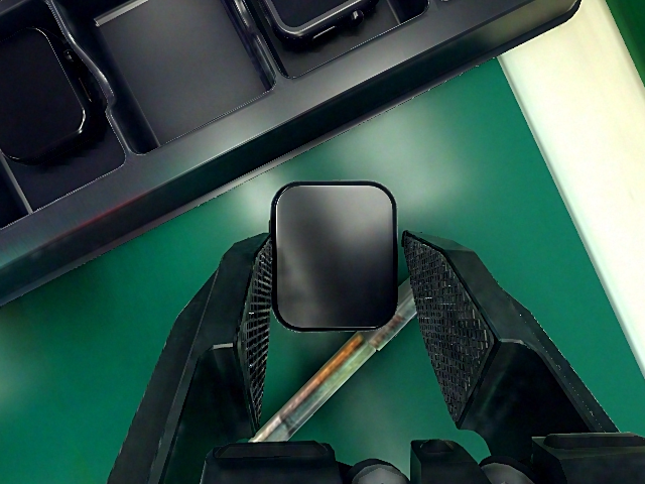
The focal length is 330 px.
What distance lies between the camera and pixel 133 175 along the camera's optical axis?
11.8 centimetres

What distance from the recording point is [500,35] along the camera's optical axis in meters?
0.129

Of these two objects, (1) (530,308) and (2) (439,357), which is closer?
(2) (439,357)

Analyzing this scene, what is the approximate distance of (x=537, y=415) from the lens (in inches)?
2.01

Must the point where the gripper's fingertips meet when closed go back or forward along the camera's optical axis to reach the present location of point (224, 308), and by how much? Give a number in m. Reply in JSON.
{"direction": "back", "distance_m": 0.046}

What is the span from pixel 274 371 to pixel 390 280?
0.247 ft

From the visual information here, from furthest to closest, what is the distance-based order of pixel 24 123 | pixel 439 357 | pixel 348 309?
pixel 24 123 > pixel 348 309 > pixel 439 357

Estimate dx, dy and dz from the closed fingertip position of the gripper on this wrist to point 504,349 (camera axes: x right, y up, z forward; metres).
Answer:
(0.026, -0.019, -0.050)

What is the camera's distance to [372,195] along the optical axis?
98 millimetres

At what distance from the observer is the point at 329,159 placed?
14.0 centimetres

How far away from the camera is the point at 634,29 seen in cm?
14.1

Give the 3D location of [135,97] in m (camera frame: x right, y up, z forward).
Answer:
(-0.078, 0.060, 0.136)

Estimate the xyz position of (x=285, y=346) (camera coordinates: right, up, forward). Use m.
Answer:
(-0.016, -0.045, 0.142)

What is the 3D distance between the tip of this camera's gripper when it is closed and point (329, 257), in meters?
0.009

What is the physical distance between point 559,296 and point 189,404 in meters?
0.154

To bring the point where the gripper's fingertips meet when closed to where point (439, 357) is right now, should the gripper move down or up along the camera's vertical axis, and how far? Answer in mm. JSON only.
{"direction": "down", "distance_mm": 28}

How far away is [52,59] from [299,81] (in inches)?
3.76

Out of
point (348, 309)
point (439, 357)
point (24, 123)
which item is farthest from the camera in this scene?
point (24, 123)

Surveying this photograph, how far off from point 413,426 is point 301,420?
0.050 meters

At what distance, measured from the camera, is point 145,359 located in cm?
14.2

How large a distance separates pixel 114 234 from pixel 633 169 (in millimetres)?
220

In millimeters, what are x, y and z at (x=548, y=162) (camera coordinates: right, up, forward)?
(96, 34, 140)

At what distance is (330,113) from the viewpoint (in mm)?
125

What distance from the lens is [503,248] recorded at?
14.1 cm

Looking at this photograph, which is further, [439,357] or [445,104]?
[445,104]

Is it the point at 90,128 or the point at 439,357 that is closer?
the point at 439,357

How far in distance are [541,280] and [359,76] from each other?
4.48 inches
